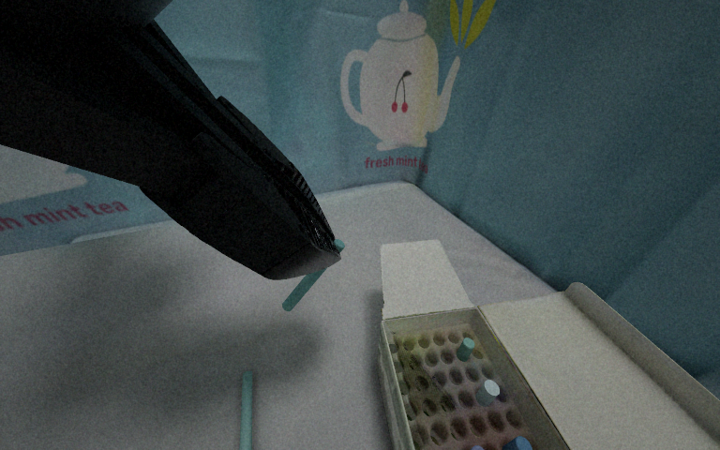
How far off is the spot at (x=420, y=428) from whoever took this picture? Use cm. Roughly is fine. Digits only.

14

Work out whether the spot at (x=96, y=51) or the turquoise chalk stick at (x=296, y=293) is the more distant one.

turquoise chalk stick at (x=296, y=293)

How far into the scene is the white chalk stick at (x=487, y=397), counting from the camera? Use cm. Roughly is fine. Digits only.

14

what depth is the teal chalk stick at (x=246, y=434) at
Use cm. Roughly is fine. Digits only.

17

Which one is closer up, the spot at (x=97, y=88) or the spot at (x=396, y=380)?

spot at (x=97, y=88)

